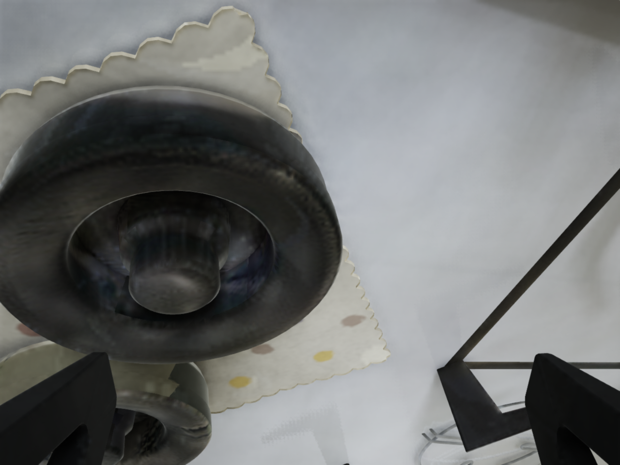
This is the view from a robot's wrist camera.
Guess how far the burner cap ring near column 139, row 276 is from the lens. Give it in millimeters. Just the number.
185

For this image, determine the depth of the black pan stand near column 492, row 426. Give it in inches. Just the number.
13.5

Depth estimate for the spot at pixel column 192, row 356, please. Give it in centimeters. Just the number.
23.9

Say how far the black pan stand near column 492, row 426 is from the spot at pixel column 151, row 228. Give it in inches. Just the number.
10.2

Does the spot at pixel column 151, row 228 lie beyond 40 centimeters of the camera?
no

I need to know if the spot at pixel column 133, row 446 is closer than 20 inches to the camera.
yes

